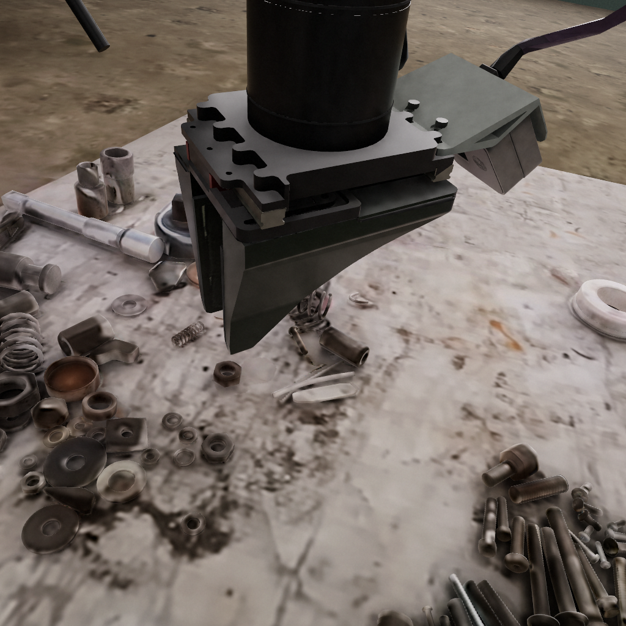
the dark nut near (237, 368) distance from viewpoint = 28 centimetres
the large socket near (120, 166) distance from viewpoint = 39 centimetres
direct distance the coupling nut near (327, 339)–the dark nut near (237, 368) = 6 centimetres
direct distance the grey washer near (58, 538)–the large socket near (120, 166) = 27 centimetres
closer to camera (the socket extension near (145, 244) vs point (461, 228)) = The socket extension near (145, 244)
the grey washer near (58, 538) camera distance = 20 centimetres
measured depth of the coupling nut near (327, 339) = 31 centimetres
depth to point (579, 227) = 49 centimetres
